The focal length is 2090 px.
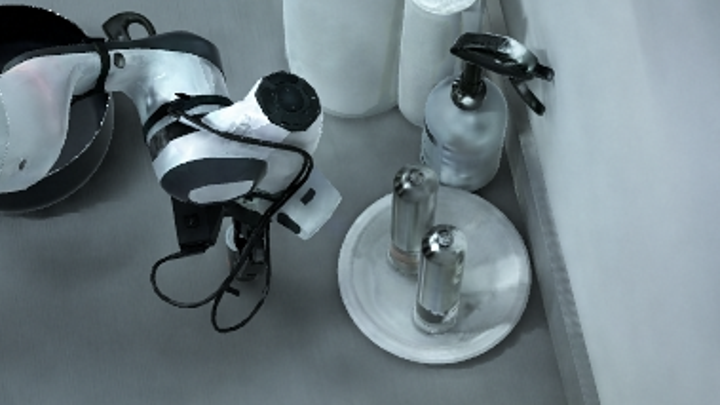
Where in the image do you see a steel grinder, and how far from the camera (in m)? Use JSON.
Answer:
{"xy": [396, 259], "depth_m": 2.464}

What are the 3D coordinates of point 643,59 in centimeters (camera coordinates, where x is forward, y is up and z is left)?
(187.6, 12.7, -25.3)

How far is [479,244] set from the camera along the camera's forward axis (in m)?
2.512

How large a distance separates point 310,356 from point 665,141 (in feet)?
2.390

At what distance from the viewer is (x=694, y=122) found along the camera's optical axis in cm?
173.6

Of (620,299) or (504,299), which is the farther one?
(504,299)

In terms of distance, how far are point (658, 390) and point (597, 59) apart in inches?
12.93

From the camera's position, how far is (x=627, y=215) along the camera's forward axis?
2.038m

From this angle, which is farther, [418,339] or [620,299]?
[418,339]

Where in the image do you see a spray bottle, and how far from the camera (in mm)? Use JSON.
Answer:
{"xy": [468, 154], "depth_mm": 2444}

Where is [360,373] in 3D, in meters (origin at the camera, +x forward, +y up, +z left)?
(2.442, -0.199, 0.000)

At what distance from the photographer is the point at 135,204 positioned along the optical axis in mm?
2529

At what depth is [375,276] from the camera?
8.175 ft

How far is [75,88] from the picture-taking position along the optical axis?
2.099 m

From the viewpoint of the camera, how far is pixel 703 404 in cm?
185.8

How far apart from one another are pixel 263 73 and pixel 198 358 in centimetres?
38.6

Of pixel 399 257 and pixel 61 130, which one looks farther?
pixel 399 257

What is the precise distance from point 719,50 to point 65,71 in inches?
27.91

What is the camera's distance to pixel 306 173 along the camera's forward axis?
86.25 inches
